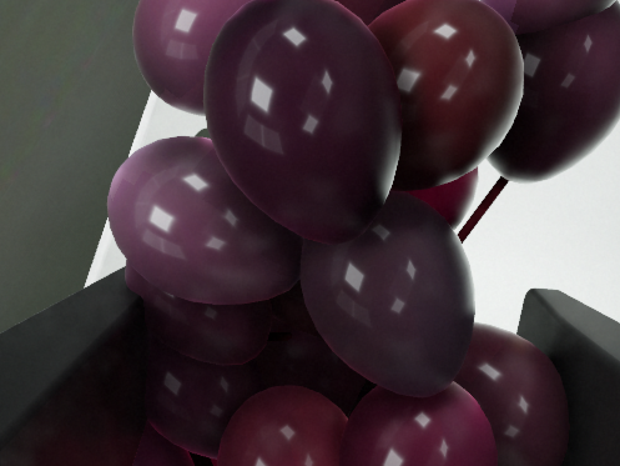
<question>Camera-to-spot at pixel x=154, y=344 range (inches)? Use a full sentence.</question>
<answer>The spot at pixel x=154, y=344 has a depth from the camera of 3.9 inches.</answer>
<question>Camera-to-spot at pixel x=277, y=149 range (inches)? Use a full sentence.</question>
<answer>The spot at pixel x=277, y=149 has a depth from the camera of 2.5 inches.</answer>
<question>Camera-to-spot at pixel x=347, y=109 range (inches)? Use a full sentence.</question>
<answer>The spot at pixel x=347, y=109 has a depth from the camera of 2.5 inches.</answer>
